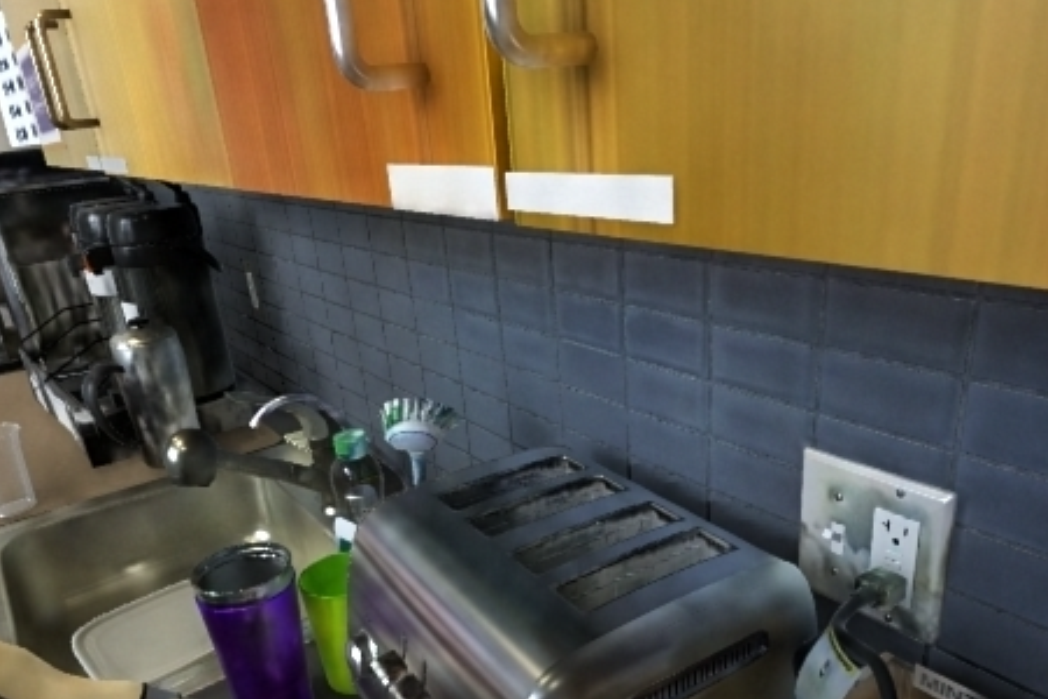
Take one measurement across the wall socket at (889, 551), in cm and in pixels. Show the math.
Physical span ≈ 10.6 cm
Endpoints: (801, 524), (947, 570)
Apparent span = sqrt((947 - 801)^2 + (570 - 524)^2) = 153 px
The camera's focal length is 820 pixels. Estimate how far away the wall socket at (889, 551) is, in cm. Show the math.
Depth = focal length * physical span / apparent span = 820 * 10.6 / 153 = 56.8 cm
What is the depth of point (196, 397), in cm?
143.1
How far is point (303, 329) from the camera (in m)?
1.395
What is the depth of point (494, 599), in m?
0.537
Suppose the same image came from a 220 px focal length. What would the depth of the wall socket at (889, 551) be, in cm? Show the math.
Depth = focal length * physical span / apparent span = 220 * 10.6 / 153 = 15.2 cm
